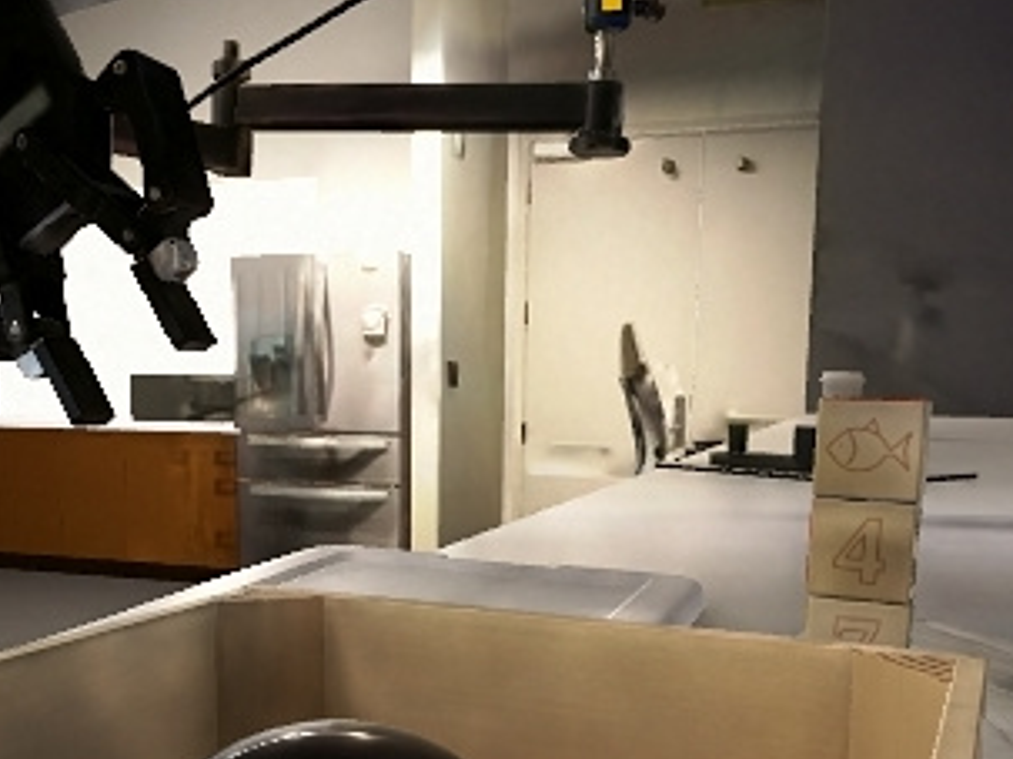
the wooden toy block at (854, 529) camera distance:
354 mm
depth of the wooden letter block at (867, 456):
350 mm
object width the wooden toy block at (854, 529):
31 mm
